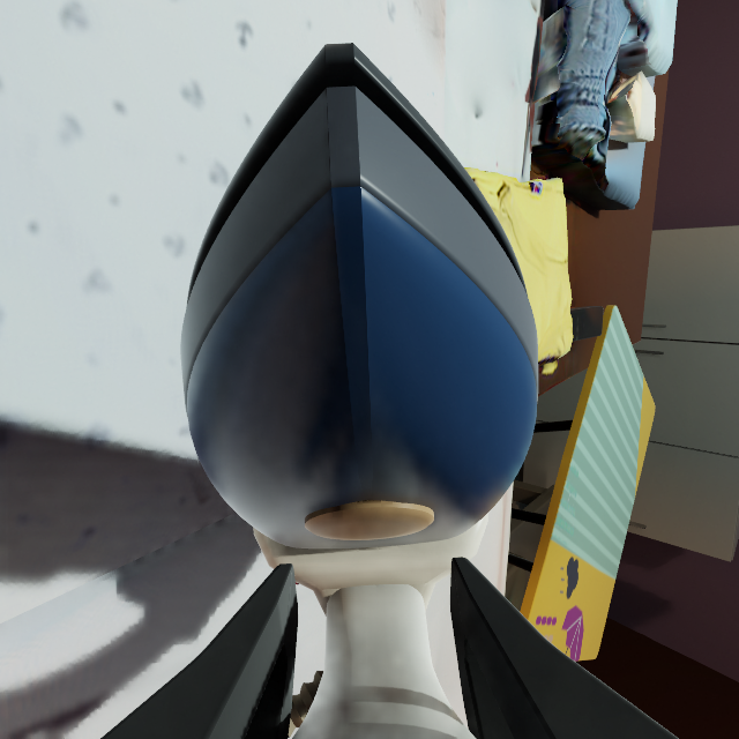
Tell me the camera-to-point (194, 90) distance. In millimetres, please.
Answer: Approx. 190 mm
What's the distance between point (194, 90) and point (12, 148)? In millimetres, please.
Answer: Approx. 70 mm
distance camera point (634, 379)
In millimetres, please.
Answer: Approx. 795 mm
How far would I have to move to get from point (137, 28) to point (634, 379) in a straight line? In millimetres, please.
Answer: Approx. 811 mm
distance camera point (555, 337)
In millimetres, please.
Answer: Approx. 464 mm
